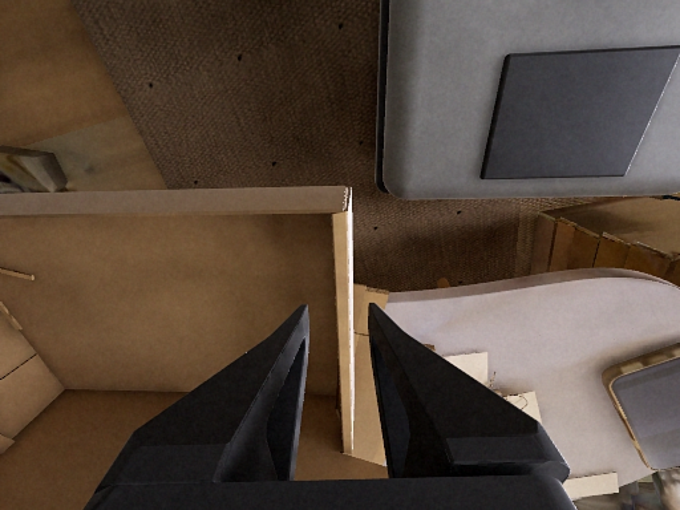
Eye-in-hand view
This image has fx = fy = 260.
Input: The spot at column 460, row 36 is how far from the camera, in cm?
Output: It's about 30.9 cm away.
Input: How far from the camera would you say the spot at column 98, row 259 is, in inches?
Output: Its depth is about 7.4 in.
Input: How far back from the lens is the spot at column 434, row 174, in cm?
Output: Roughly 38.1 cm from the viewpoint.
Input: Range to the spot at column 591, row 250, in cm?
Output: I'd say 46.6 cm.
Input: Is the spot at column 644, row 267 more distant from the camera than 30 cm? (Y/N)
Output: Y
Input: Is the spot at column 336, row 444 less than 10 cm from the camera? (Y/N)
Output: N
